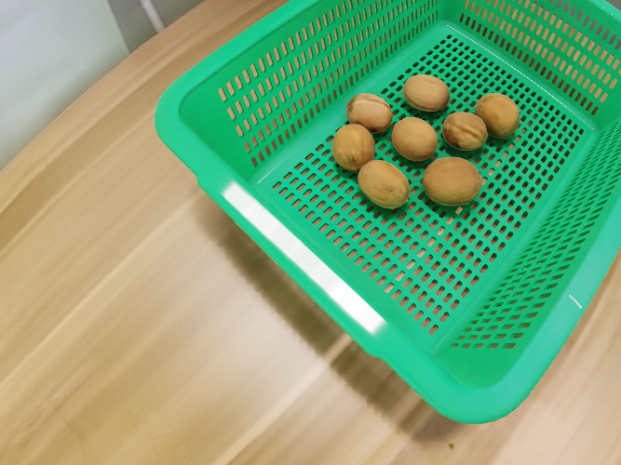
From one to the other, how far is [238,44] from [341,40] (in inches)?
3.62

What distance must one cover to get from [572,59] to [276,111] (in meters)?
0.27

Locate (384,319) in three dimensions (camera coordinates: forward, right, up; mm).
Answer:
(191, 33, -38)

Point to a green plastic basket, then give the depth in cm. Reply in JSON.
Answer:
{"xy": [612, 185], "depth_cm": 23.2}

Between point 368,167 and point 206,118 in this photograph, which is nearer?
point 206,118

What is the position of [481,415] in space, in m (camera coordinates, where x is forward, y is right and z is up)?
(0.174, 0.077, -0.080)

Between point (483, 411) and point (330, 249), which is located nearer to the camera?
point (483, 411)

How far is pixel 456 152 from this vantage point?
13.38 inches

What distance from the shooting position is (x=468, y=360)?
0.23 m

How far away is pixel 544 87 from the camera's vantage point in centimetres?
36.5

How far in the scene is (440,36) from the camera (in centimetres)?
39.2

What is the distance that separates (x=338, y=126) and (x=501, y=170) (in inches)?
5.40

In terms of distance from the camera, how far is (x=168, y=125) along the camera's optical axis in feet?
0.77

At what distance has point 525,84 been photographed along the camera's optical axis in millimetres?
369

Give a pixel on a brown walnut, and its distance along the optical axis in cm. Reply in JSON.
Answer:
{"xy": [380, 183], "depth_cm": 29.9}

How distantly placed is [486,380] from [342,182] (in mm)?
189

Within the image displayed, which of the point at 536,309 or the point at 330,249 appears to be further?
the point at 330,249

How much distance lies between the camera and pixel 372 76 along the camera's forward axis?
14.49 inches

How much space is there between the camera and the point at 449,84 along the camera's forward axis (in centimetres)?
36.9
